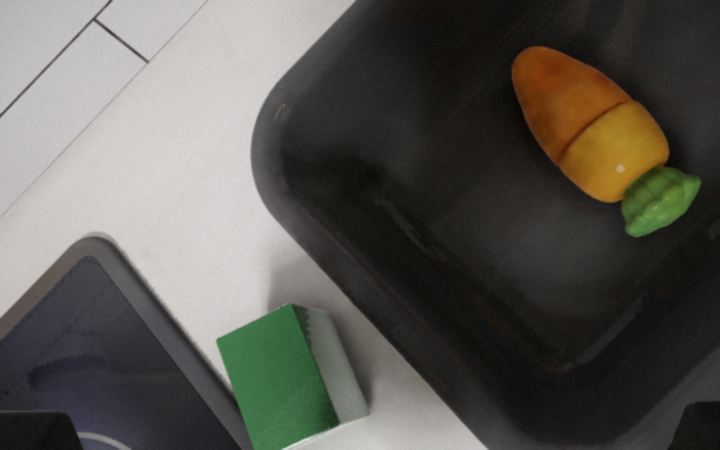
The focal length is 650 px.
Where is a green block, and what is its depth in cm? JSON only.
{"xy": [280, 378], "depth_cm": 18.6}
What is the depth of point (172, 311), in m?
0.240
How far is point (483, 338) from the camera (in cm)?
25.2
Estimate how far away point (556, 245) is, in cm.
26.9
